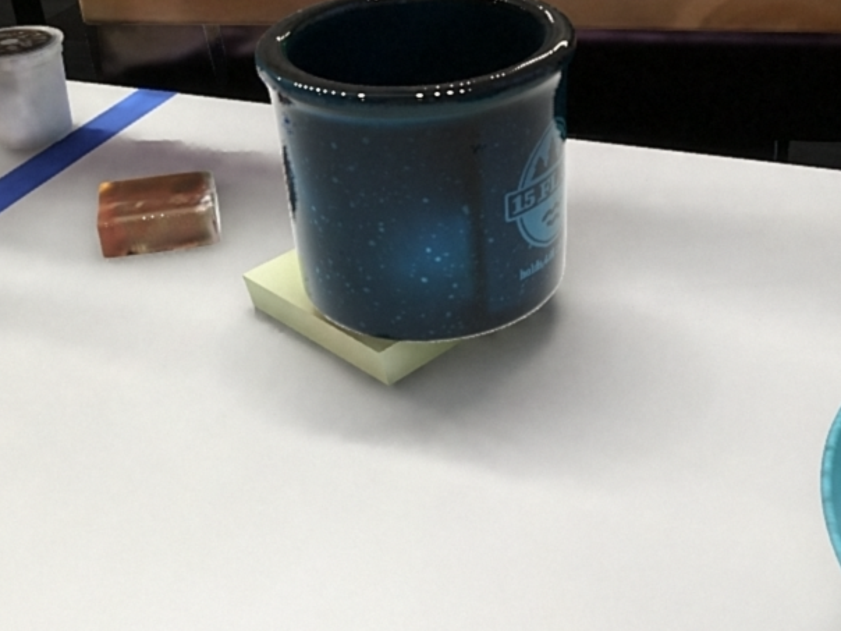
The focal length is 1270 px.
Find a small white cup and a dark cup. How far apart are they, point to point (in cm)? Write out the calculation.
Small white cup: pixel (29, 114), depth ≈ 60.0 cm
Dark cup: pixel (442, 173), depth ≈ 38.9 cm
Offset across the image ≈ 21.1 cm
Depth offset = 60.0 − 38.9 = 21.1 cm
Distance = √(offset across the image² + depth offset²) = √(21.1² + 21.1²) = 29.8 cm
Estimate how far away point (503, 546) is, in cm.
36.3
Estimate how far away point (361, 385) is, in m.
0.433
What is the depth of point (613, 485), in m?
0.383
